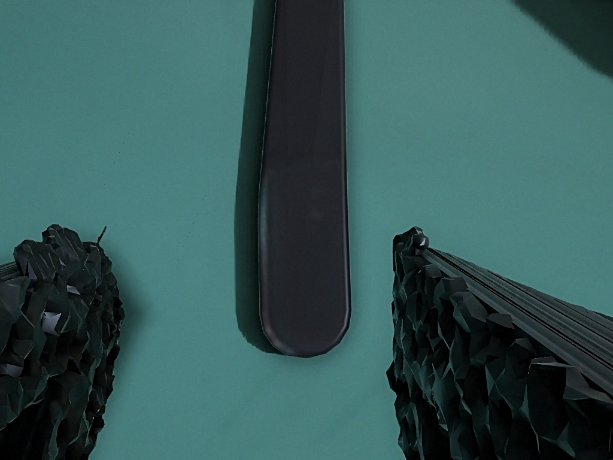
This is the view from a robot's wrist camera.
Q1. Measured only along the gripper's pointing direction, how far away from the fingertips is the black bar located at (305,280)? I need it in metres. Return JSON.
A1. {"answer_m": 0.038}

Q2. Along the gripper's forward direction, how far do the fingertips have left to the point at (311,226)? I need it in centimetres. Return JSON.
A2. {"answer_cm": 4.5}

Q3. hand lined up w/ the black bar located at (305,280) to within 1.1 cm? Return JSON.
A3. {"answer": false}

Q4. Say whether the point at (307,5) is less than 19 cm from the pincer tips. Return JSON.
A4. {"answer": true}

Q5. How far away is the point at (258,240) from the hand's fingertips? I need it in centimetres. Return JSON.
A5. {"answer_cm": 4.8}

